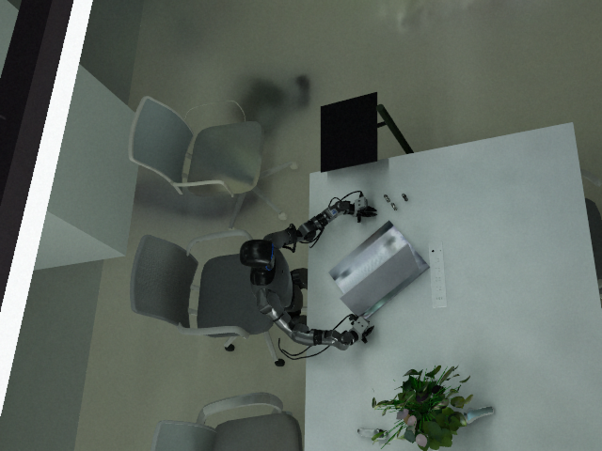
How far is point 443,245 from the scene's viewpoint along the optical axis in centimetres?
283.7

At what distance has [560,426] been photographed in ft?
7.830

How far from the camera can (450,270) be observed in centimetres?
278.2

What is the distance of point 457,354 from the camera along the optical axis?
2632 mm

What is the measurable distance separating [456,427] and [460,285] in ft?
2.087

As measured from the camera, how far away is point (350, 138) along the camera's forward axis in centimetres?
308.8

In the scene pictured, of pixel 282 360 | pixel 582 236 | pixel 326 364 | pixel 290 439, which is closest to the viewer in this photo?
pixel 582 236

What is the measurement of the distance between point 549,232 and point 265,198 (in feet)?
6.171

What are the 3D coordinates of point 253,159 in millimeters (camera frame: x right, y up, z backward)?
(-272, 379, -3792)

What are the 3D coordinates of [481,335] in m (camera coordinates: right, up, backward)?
(0.713, -0.438, -2.624)

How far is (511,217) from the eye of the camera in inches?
108.90

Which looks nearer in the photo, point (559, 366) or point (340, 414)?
point (559, 366)

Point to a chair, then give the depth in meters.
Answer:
(222, 297), 3.496 meters

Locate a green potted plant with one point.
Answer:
(429, 415)

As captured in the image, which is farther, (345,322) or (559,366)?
(345,322)

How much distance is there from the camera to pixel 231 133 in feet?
12.889

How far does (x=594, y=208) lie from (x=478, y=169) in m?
0.542

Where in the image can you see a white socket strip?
[435,252]

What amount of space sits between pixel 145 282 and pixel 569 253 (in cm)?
195.8

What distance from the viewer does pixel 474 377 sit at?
2572 millimetres
